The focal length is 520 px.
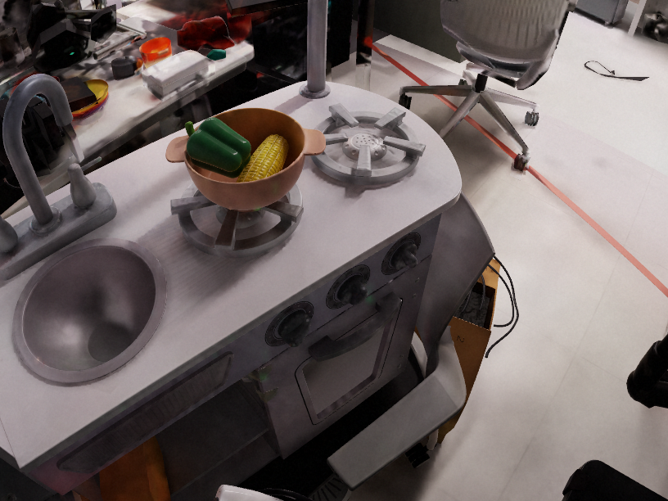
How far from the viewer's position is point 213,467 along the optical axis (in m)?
0.62

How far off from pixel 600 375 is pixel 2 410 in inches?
59.59

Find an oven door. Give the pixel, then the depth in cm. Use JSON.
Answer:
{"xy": [358, 337], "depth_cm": 57.4}

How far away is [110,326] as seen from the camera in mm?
521

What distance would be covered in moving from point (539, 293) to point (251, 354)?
4.421 ft

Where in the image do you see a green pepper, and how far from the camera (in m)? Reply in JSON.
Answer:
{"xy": [225, 157], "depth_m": 0.466}

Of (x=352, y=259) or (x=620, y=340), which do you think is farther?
(x=620, y=340)

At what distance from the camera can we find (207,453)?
630 mm

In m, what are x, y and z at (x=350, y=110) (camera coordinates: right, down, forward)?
(0.020, -0.184, 0.669)

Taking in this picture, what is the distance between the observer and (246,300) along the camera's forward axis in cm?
46.7

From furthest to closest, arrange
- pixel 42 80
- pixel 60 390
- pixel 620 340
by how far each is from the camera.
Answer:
pixel 620 340, pixel 42 80, pixel 60 390

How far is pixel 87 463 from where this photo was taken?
0.41m

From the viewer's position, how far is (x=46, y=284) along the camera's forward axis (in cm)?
48.5

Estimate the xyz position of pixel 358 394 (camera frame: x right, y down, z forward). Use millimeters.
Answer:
(34, 220, 773)

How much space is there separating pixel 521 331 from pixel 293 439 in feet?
3.33

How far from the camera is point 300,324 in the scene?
0.50 metres

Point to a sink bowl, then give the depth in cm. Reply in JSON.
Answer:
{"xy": [109, 293], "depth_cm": 52.9}

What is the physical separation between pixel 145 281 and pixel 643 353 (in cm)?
154.3

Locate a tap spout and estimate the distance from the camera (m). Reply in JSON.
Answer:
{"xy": [11, 146], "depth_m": 0.424}

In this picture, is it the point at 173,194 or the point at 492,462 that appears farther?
the point at 492,462

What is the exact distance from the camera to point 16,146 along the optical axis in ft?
1.40
